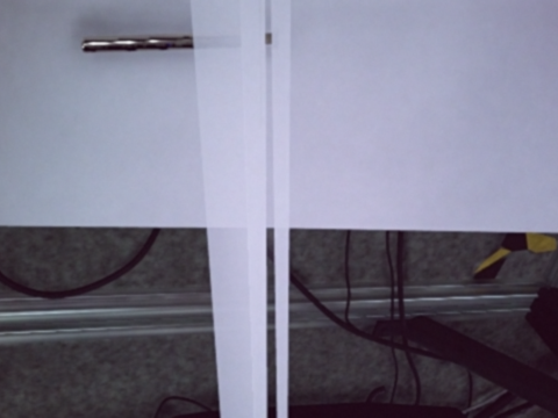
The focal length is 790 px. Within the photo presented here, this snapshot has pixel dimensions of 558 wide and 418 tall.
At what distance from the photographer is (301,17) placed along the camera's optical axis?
32.0 centimetres

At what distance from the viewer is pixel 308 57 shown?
1.087ft

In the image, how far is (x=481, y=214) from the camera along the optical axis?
41.6 cm

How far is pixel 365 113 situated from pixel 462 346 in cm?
100.5

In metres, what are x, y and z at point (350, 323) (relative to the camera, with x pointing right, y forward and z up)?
(0.118, 1.309, -0.189)

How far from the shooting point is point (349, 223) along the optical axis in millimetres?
391

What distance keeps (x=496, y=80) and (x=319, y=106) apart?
0.289ft

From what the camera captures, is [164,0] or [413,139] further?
[413,139]

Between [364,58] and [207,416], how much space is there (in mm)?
1120

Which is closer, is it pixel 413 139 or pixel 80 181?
pixel 80 181

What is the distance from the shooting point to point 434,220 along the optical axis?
40.8 cm

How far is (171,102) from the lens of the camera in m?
0.324

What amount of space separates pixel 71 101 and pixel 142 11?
1.80 inches

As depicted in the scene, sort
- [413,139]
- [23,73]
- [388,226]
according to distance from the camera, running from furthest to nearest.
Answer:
[388,226], [413,139], [23,73]

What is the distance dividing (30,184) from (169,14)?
0.091 metres

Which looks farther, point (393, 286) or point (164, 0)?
point (393, 286)

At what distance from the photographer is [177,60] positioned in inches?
12.38

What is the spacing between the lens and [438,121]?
1.220 ft

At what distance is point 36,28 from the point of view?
291 millimetres

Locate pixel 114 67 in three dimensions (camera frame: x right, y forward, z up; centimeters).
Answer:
(-6.4, 30.8, 5.5)

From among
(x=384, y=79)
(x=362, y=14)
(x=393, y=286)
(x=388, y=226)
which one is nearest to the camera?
(x=362, y=14)

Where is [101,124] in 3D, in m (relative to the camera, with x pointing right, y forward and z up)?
(-0.071, 0.320, 0.034)

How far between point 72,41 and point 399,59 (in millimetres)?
138
